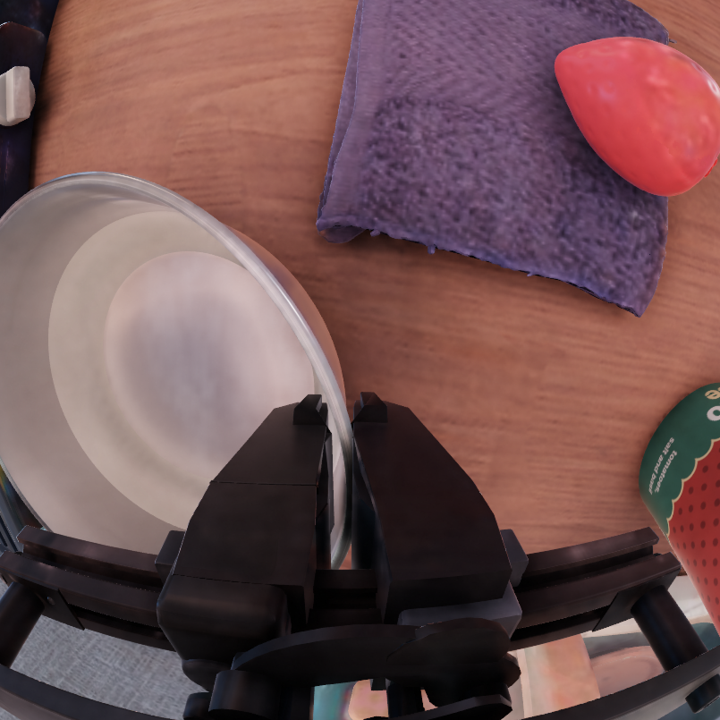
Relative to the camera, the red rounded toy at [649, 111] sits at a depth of 5.5 cm.
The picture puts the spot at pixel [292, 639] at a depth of 2.6 cm.
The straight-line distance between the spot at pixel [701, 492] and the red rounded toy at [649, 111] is 10.9 cm.
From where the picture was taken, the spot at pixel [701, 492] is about 8.7 cm away.
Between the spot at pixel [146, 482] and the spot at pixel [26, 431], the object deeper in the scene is the spot at pixel [146, 482].
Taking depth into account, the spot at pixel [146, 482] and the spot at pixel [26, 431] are 4.9 cm apart.
